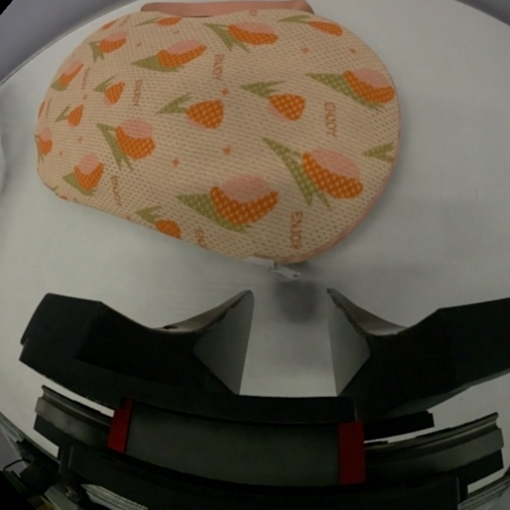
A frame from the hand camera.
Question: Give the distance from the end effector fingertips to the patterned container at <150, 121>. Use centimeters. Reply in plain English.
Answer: Close to 12.6 cm.

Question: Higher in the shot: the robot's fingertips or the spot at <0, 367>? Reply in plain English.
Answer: The robot's fingertips are higher in the shot.

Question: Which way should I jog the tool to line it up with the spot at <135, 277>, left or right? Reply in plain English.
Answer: Left, that's it.

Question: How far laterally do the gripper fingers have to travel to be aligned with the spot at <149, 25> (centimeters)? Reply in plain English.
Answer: About 11.0 cm left, I think.

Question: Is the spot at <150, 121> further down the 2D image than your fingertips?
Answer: No.

